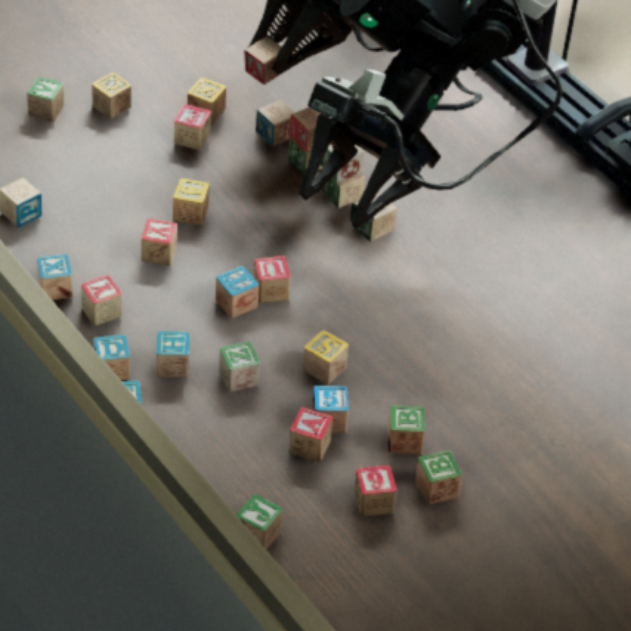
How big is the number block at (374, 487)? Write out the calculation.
Actual span: about 4.0 cm
Opposite edges: (372, 467), (377, 514)
Span in the image = sqrt((377 - 372)^2 + (514 - 467)^2) = 47 px
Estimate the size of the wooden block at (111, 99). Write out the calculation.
Actual span: about 4.8 cm
Opposite edges: (111, 72), (111, 117)
Span in the image = 117 - 72 = 45 px
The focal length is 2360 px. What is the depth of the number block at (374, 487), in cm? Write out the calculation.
Distance = focal length * actual span / span in the image = 2360 * 4.0 / 47 = 200.9 cm
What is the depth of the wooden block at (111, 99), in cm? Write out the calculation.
Distance = focal length * actual span / span in the image = 2360 * 4.8 / 45 = 251.7 cm
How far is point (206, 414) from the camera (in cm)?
211.8
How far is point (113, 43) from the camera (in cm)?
251.2
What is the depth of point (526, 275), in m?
2.255
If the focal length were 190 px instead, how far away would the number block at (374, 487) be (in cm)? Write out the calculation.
Distance = focal length * actual span / span in the image = 190 * 4.0 / 47 = 16.2 cm
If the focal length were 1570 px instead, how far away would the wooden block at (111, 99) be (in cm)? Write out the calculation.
Distance = focal length * actual span / span in the image = 1570 * 4.8 / 45 = 167.5 cm
